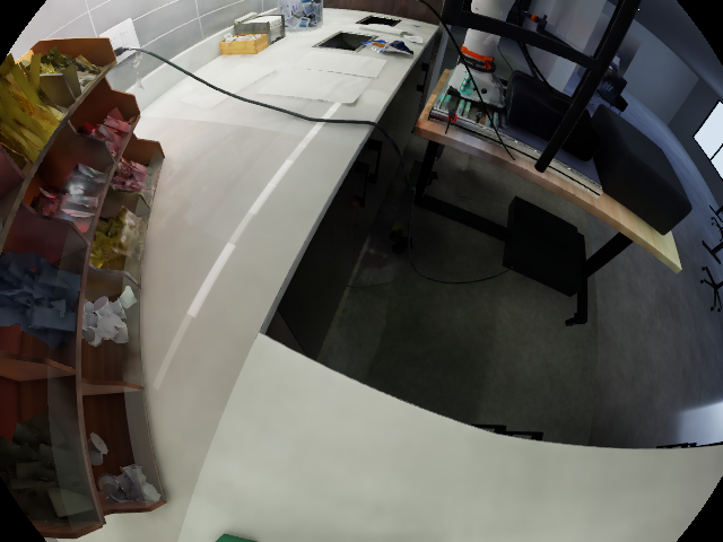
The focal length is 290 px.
**Question:** Let me know the depth of pixel (191, 399). Answer in a sentence.
**Answer:** It's about 313mm away.

**Question:** What distance separates pixel (312, 59) from the camera? Tell me briefly.
**Answer:** Maybe 773mm.

**Question:** Give me the range from the camera to pixel (468, 139). Answer in a sentence.
**Answer:** I'd estimate 764mm.

**Question:** Pixel (488, 199): how much farther than pixel (461, 261)? Answer in a sentence.
**Answer:** It's 237mm farther away.

**Question:** Relative to the camera, is pixel (304, 192) nearer than the white paper sheet at (346, 64)? Answer yes or no.
**Answer:** Yes

